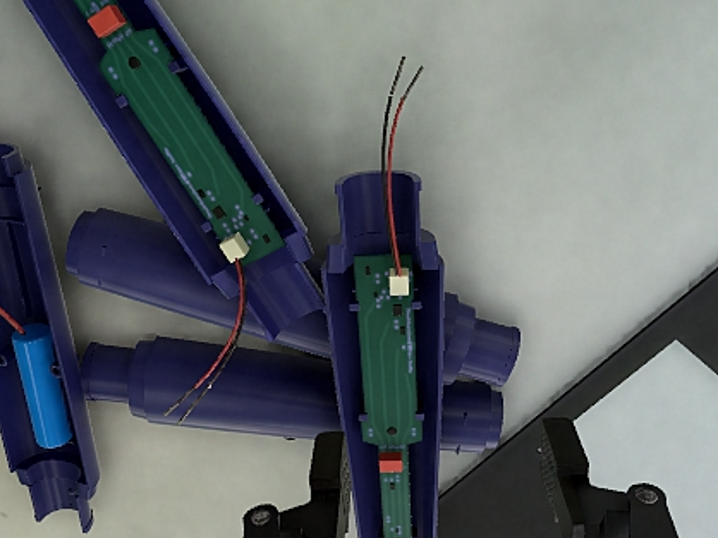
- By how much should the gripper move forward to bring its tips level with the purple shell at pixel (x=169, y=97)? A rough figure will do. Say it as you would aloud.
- Three inches.
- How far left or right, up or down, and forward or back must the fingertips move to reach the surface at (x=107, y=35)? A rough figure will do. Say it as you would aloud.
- Four inches left, then four inches up, then three inches forward.
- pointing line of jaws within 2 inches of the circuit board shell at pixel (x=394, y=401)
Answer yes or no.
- Yes.
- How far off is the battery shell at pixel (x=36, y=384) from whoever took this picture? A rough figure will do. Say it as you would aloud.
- Ten inches.
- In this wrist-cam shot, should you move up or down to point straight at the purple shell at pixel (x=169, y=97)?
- Up.
